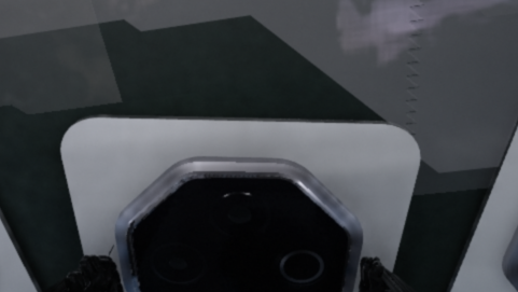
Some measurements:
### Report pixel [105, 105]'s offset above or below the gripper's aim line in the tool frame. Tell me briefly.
Should be 1.6 in up.

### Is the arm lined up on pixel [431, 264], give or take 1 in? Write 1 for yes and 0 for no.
0

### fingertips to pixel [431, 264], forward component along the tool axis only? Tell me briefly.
Roughly 0.3 in ahead of the tips.

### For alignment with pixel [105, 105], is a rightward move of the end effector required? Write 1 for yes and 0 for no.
0

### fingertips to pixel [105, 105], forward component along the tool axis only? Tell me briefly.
0.3 in.

